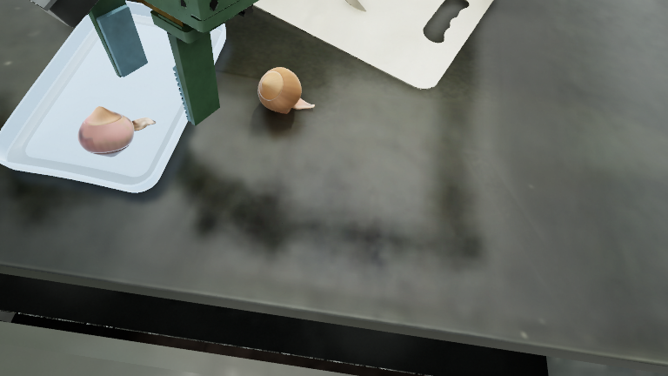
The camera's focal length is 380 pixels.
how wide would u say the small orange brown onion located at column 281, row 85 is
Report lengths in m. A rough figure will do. 0.03 m
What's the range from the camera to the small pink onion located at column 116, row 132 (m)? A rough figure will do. 0.28 m
